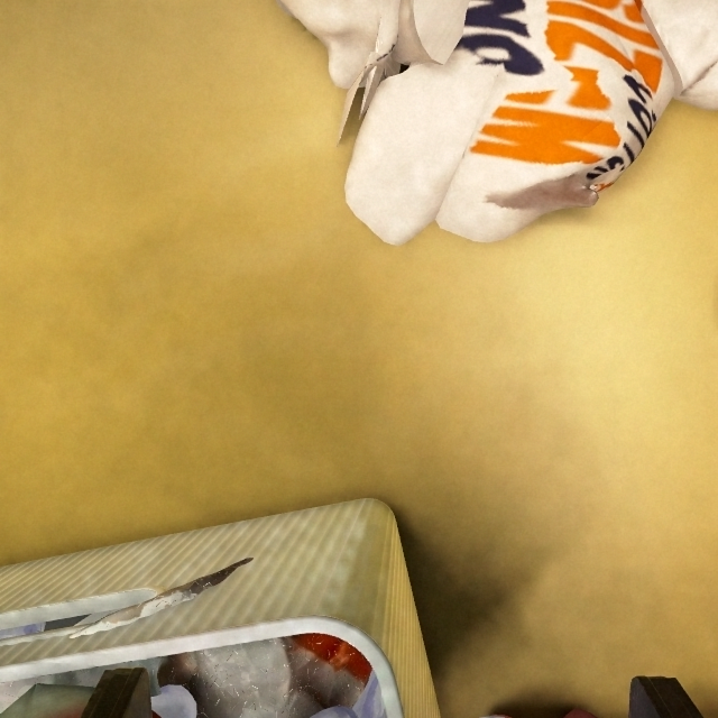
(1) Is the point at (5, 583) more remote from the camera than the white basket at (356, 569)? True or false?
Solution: True.
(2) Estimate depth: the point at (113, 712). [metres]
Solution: Around 0.136 m.
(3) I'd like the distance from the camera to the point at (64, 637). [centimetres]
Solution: Around 30.8 cm.
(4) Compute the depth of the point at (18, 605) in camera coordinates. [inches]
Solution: Around 14.5 in.
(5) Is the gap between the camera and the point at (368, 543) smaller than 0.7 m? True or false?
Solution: True.
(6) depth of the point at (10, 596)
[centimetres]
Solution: Around 38.5 cm.
